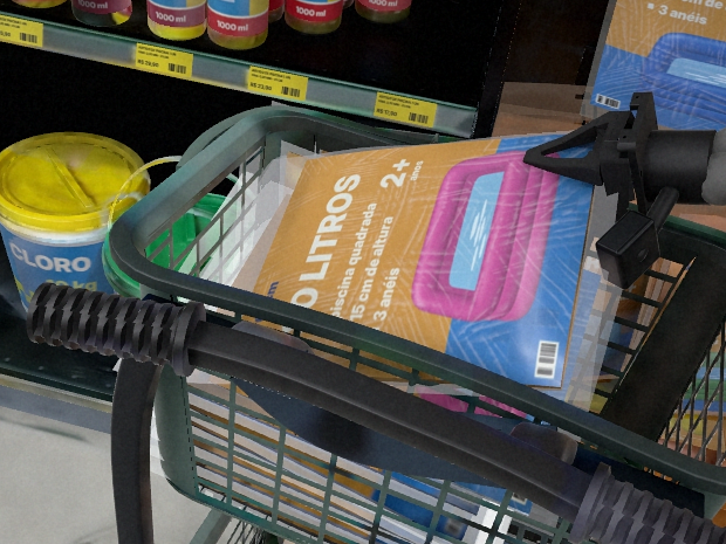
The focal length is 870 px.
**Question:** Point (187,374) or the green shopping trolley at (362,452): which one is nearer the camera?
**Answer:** point (187,374)

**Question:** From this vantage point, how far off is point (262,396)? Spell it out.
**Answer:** sixty-five centimetres

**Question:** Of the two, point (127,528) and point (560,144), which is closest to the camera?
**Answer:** point (560,144)

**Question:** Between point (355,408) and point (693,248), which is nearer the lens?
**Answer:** point (355,408)

